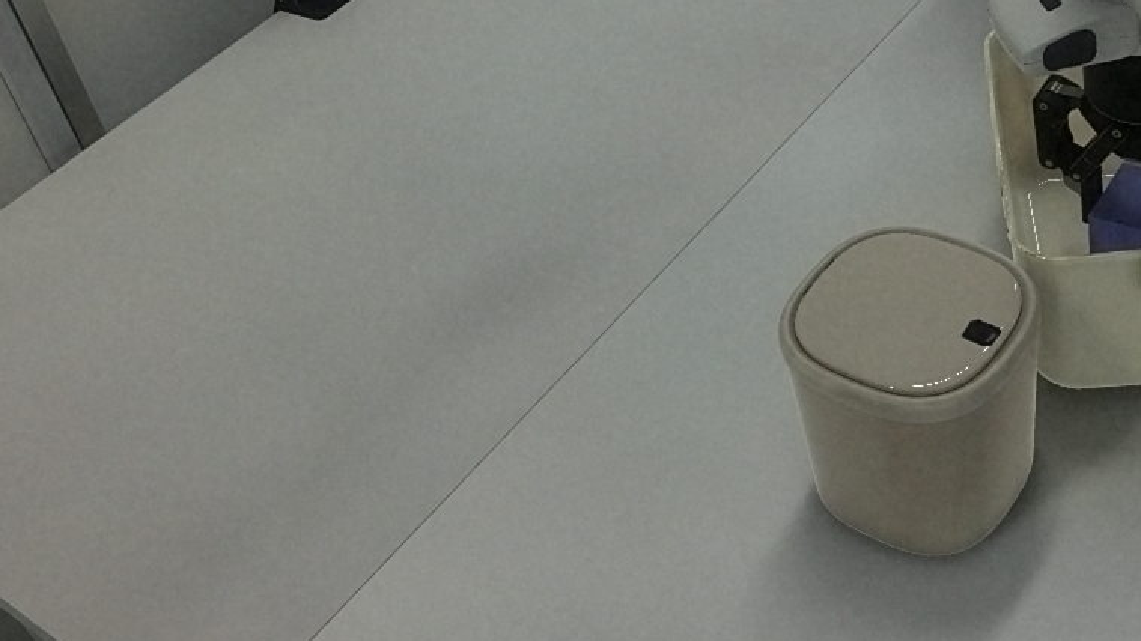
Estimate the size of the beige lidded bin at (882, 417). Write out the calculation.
True size ≈ 18.5 cm
Edge pixels: (897, 549), (914, 227)
Apparent size = √((914 − 897)² + (549 − 227)²) = 322 px
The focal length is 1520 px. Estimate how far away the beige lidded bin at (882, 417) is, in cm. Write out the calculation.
Distance = focal length × true size / apparent size = 1520 × 18.5 / 322 = 87.3 cm
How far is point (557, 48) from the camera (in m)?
1.368
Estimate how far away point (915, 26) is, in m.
1.294
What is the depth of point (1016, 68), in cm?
106.2
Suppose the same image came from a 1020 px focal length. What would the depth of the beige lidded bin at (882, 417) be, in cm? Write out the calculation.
Distance = focal length × true size / apparent size = 1020 × 18.5 / 322 = 58.6 cm
